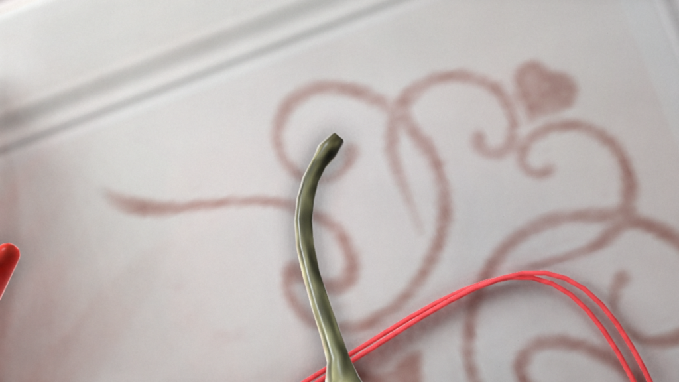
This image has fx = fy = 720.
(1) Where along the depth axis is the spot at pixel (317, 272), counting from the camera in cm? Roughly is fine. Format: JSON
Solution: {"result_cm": 11}
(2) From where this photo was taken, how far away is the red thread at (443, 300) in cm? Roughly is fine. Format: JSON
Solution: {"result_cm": 13}
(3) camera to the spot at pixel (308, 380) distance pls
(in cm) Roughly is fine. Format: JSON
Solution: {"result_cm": 13}
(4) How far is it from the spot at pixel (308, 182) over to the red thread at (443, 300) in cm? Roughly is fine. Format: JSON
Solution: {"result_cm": 4}
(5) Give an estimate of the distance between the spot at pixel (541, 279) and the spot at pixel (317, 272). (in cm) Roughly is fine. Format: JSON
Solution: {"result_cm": 4}
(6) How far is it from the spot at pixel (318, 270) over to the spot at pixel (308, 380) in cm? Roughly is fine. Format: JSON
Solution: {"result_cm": 3}
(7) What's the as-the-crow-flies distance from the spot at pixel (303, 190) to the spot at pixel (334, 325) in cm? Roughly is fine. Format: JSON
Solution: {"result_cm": 2}
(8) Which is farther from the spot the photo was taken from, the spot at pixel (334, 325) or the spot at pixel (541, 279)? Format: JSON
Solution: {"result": "spot at pixel (541, 279)"}
